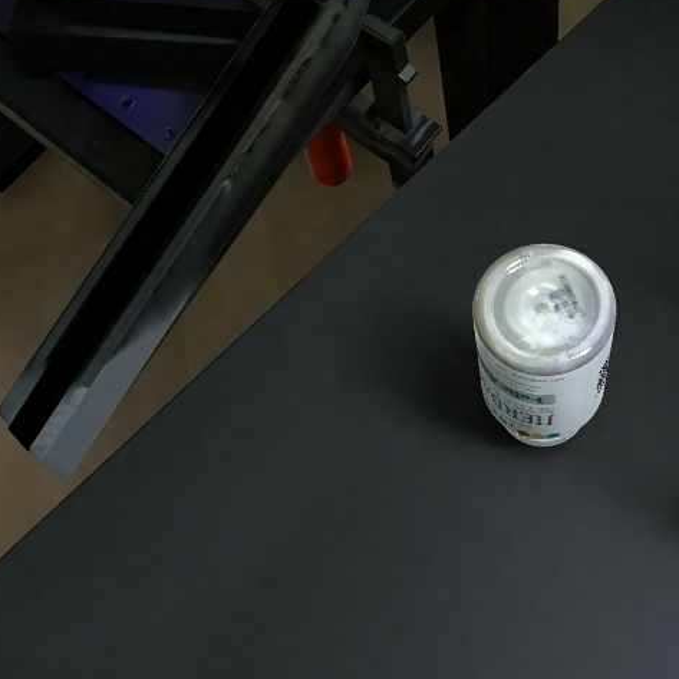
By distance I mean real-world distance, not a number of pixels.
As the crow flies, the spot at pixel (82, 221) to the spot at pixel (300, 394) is 0.991 meters.
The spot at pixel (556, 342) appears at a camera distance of 0.387 meters.
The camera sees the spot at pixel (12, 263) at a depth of 1.428 meters.
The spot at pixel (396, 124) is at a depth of 0.607 meters.
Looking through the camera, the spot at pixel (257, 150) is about 0.485 meters away.
